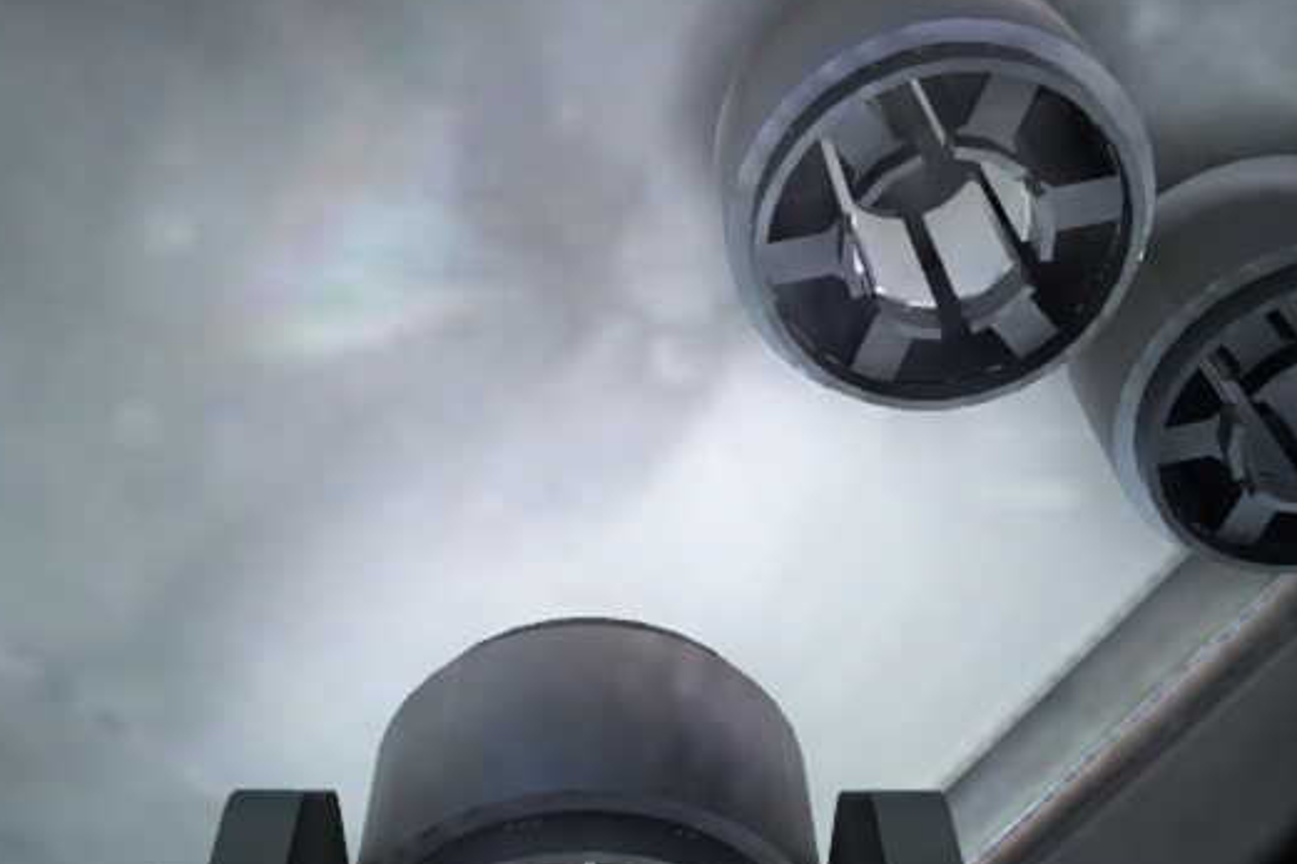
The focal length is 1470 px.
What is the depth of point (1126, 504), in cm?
16.5
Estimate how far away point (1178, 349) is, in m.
0.129
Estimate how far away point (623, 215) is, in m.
0.146
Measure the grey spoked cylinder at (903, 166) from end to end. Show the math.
Physical size ≈ 3.9 cm
Opposite edges: (779, 17), (1065, 360)
Apparent size = sqrt((1065 - 779)^2 + (360 - 17)^2) = 447 px
